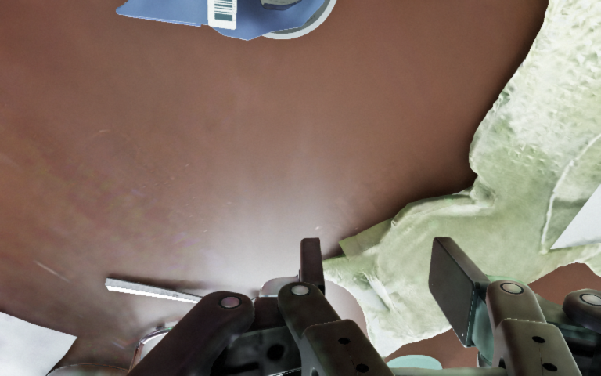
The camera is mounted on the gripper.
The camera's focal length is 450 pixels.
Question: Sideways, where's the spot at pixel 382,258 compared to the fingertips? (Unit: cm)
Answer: It's 3.9 cm right.

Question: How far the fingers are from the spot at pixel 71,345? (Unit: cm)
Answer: It measures 41.8 cm.

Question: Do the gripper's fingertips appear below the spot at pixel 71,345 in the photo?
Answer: No.

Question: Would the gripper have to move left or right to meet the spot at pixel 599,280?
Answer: Confirmed: right.

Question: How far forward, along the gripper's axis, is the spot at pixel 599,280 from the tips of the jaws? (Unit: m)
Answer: 0.192 m more.

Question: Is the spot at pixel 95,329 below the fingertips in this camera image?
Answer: Yes.

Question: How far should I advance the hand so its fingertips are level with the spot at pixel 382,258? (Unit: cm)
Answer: About 15.6 cm along the axis.

